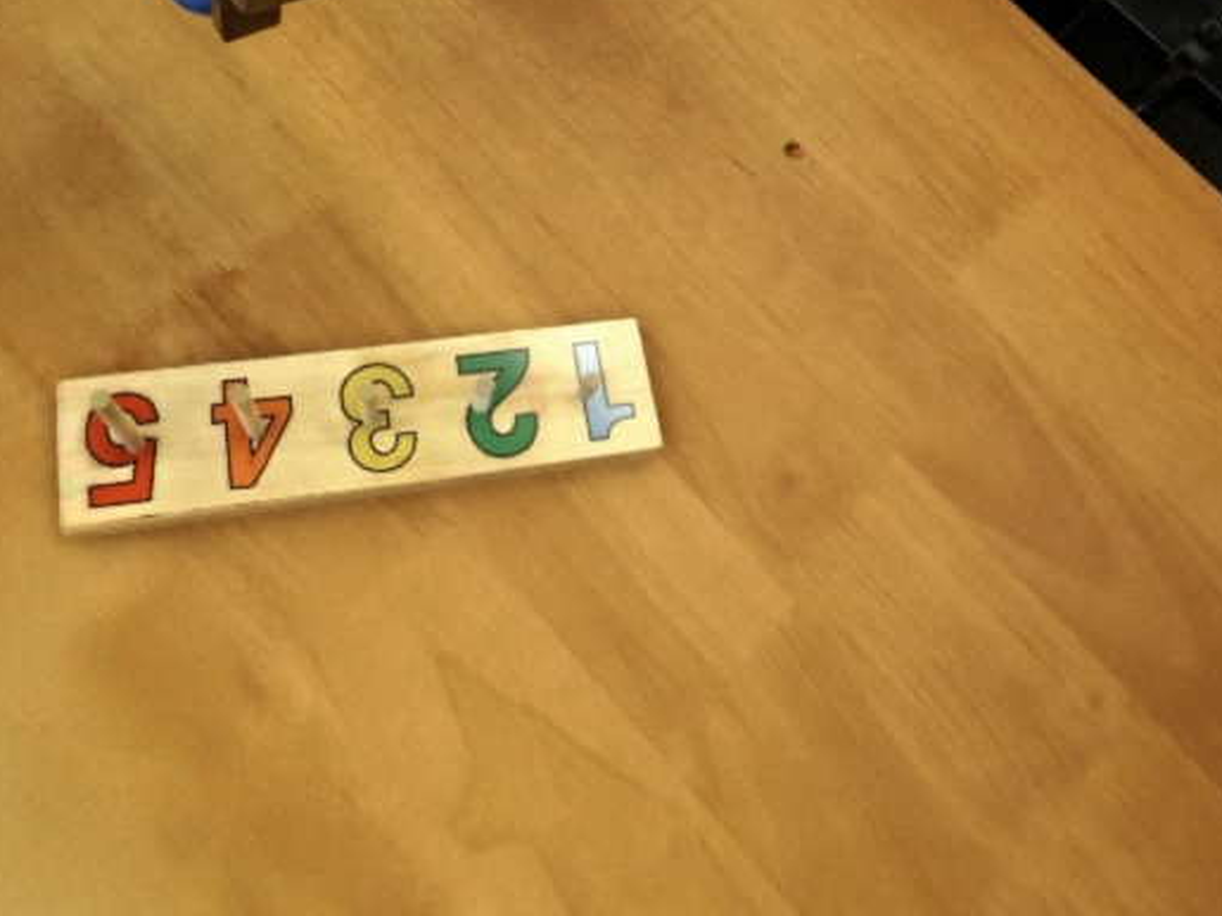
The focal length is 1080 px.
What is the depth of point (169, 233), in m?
0.421
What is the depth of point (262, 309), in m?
0.416
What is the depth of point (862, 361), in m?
0.447
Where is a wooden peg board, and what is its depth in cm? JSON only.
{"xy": [300, 440], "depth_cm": 38.9}
